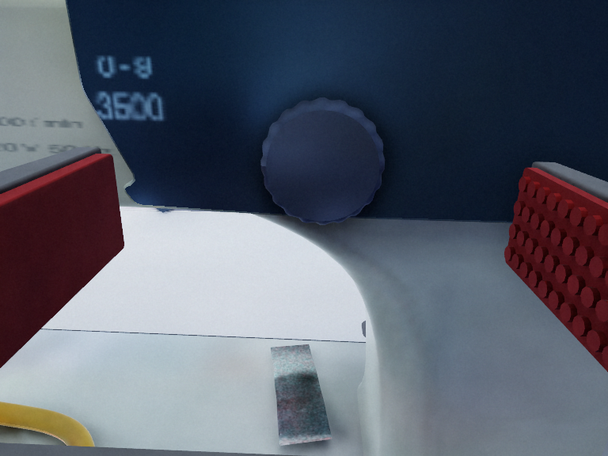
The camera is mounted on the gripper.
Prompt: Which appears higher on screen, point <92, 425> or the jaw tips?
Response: the jaw tips

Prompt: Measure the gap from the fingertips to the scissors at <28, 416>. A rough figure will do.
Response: 22 cm

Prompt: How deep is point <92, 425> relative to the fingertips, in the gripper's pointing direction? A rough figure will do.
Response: 8 cm

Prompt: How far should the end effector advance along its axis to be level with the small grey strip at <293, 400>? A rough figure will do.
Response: 9 cm

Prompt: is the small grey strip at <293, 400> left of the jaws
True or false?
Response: true

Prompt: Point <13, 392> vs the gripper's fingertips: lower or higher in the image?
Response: lower

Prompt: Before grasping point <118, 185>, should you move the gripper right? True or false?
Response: false

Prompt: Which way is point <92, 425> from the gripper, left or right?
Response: left

